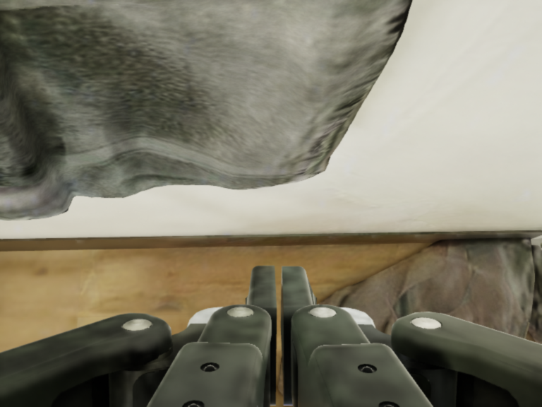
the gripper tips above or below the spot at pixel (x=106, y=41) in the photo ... below
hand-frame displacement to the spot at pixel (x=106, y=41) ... 9.7cm left, 9.8cm up, 16.1cm forward
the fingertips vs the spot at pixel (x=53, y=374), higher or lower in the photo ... higher
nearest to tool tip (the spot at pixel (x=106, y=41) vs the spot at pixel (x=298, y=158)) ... the spot at pixel (x=106, y=41)
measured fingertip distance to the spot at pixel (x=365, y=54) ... 18.9cm
